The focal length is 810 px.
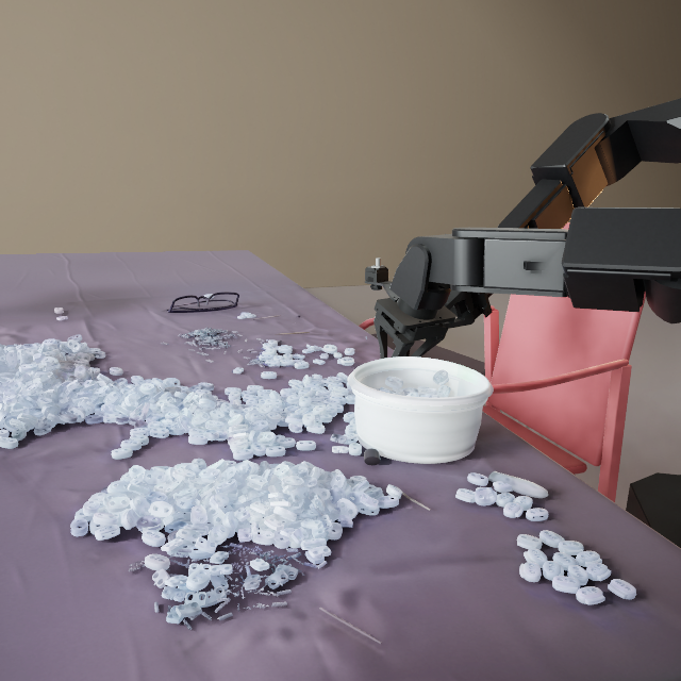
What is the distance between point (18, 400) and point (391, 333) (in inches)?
18.77

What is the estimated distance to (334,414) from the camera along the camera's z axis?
3.356 ft

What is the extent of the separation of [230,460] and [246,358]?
369 millimetres

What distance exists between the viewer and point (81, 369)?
1076mm

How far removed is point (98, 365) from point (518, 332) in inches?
33.38

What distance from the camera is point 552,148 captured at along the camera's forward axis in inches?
56.11

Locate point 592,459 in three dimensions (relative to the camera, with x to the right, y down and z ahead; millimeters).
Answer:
(445, 210, 1426)

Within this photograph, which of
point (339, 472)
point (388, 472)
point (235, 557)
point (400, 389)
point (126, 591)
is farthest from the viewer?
point (400, 389)

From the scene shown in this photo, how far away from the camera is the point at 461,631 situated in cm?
61.4

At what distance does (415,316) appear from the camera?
1078mm

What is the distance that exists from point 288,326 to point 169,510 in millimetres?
729

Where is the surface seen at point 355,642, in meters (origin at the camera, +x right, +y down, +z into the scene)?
(0.011, 0.223, 0.595)

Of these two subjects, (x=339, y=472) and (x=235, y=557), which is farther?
(x=339, y=472)

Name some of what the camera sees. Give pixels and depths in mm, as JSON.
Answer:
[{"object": "white plastic tub", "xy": [429, 439], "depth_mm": 888}]

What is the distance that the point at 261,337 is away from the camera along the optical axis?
1360 millimetres

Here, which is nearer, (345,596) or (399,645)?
(399,645)

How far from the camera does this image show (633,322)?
1363mm

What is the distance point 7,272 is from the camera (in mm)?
1753
